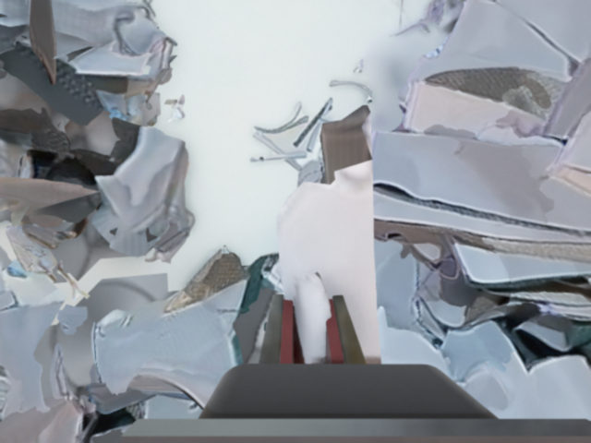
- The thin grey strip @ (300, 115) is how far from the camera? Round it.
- 40 centimeters
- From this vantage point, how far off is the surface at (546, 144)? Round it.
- 29 centimeters
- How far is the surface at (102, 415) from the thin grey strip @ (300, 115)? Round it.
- 35 centimeters
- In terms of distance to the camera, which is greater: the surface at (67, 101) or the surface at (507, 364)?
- the surface at (507, 364)
